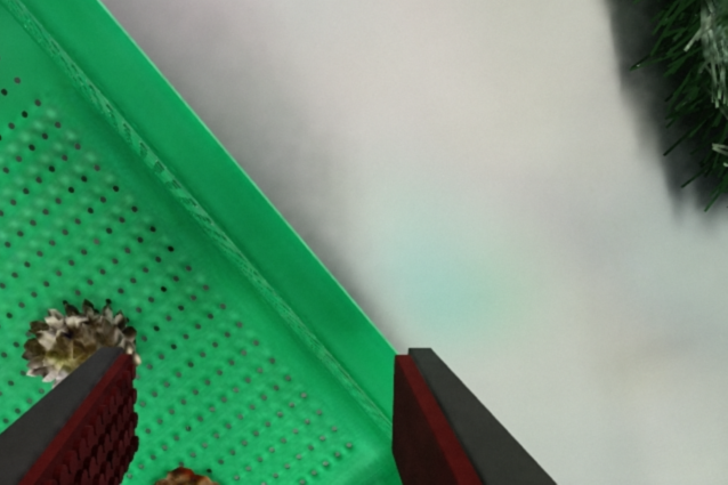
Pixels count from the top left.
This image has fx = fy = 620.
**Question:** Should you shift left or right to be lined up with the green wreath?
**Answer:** right

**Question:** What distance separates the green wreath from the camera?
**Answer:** ~0.221 m

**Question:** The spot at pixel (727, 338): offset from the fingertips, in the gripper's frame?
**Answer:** 0.223 m right, 0.045 m down, 0.176 m forward

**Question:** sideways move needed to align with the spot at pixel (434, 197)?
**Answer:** 0.071 m right

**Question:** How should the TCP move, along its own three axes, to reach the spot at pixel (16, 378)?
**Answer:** 0.119 m left, 0.053 m down, 0.146 m forward

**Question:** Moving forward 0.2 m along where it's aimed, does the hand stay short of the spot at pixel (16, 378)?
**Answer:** no

